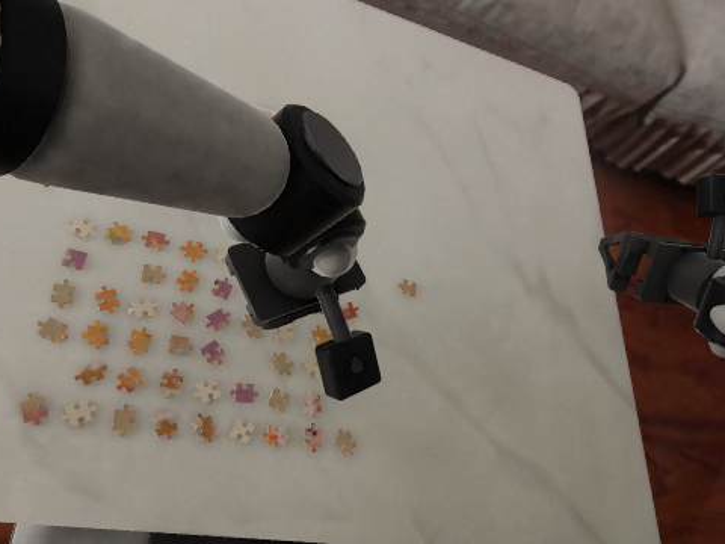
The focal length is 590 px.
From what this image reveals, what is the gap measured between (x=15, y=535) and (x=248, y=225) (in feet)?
1.806

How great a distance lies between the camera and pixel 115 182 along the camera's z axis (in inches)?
8.25

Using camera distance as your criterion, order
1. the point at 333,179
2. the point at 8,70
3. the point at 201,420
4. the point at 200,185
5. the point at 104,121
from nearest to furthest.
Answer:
the point at 8,70 < the point at 104,121 < the point at 200,185 < the point at 333,179 < the point at 201,420

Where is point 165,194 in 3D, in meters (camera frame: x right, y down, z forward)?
(-0.078, -0.031, 0.231)

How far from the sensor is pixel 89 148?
0.623ft

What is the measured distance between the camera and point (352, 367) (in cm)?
44.3

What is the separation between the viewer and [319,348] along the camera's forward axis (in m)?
0.443

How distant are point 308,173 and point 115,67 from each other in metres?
0.109

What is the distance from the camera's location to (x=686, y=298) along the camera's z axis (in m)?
0.616

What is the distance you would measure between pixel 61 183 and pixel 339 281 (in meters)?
0.296

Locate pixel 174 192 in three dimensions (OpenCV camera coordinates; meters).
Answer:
(-0.074, -0.031, 0.232)

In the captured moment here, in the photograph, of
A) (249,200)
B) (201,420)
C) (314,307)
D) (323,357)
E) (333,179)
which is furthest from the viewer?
(201,420)

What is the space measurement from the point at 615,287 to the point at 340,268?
1.386 feet

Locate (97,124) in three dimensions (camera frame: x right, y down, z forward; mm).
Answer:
(-85, -47, 186)

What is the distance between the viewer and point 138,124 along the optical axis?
0.653 feet

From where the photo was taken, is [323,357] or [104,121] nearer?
[104,121]

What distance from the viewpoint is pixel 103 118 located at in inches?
7.38

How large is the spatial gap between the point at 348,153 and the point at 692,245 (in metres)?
0.479

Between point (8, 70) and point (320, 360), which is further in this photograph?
point (320, 360)

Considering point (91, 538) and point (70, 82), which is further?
point (91, 538)

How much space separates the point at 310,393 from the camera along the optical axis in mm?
576

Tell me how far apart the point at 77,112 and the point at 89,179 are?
0.092 ft

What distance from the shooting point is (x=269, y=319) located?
0.444 metres
